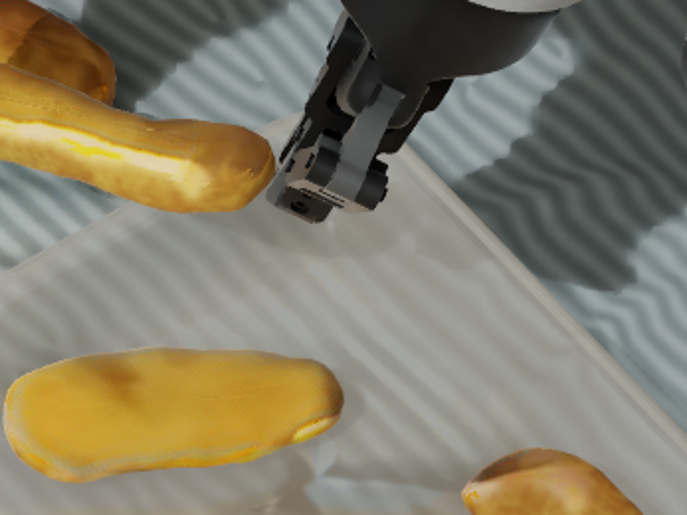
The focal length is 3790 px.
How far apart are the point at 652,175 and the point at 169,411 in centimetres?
22.7

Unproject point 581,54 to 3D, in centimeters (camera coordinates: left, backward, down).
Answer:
(-9.3, -148.7, -7.9)

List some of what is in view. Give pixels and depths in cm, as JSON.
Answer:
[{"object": "golden elongated snack", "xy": [218, 391], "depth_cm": 135.0}]

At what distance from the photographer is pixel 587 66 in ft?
4.867

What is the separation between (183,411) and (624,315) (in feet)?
0.578

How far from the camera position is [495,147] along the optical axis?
1.455 meters

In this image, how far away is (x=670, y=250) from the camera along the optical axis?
1.432 m

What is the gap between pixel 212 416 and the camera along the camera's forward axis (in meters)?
1.346

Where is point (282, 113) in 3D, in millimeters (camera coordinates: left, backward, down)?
(24, -1454, -55)

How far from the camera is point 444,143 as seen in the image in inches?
57.19

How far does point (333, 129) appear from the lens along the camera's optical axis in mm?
1277

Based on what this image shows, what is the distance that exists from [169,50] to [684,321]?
0.226 meters

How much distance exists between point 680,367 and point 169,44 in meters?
0.237

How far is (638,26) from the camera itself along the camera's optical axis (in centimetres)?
149.8

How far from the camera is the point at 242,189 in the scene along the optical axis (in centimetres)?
128.8
